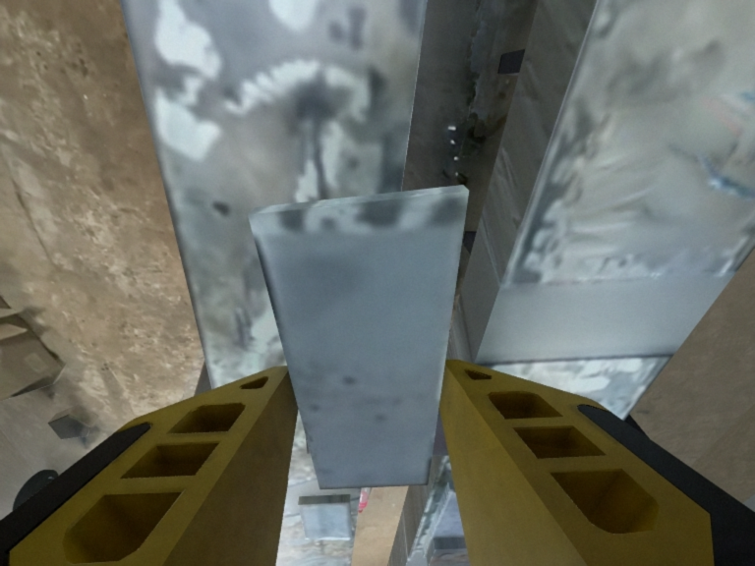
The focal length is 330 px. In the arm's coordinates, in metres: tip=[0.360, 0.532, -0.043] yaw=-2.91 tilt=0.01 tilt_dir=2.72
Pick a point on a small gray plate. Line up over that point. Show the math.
Small gray plate: at (320, 523)
Where the gripper would land: (365, 299)
Gap right in the picture ≈ -0.032 m
Gap up in the picture ≈ -0.168 m
Picture right, in the arm's axes = (cos(yaw), sin(yaw)) = (cos(-2.91), sin(-2.91)) = (-0.973, -0.230)
Picture up, in the arm's axes = (-sin(yaw), cos(yaw)) = (0.230, -0.973)
Move = gap right · picture right + gap up · picture up = -0.032 · (-0.973, -0.230) + (-0.168) · (0.230, -0.973) = (-0.008, 0.171) m
Target = tip + move = (0.360, 0.532) + (-0.008, 0.171) = (0.352, 0.703) m
Distance to move = √((-0.008)² + 0.171²) = 0.171 m
Lined up to begin with (within 0.02 m)? 0.171 ≥ 0.02, so no
